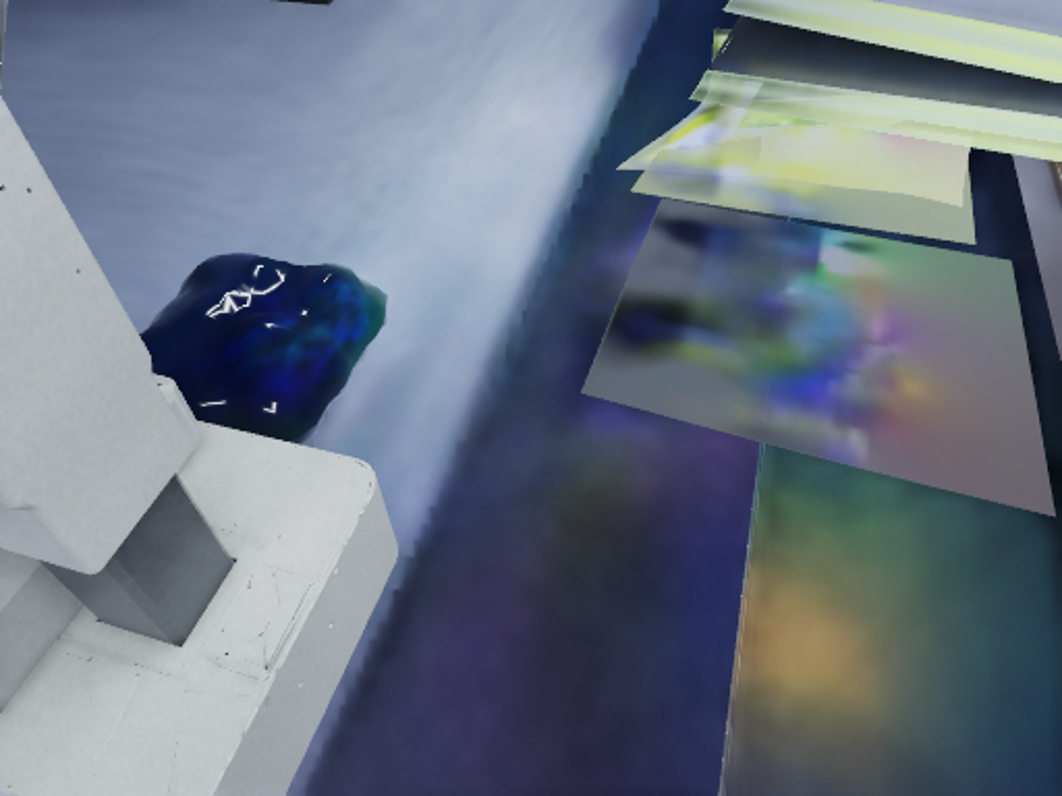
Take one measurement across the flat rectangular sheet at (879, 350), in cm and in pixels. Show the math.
Actual size ≈ 34.2 cm
Edge pixels: (623, 288), (1035, 389)
Size in pixels = √((1035 - 623)² + (389 - 288)²) = 424 px
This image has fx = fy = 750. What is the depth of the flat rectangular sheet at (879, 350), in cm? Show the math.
Depth = focal length · actual size / size in pixels = 750 · 34.2 / 424 = 60.5 cm
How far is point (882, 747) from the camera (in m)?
0.425
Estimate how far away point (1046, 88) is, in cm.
34.2
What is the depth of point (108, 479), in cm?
69.7
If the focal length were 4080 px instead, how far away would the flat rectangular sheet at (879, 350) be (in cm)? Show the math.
Depth = focal length · actual size / size in pixels = 4080 · 34.2 / 424 = 329.1 cm
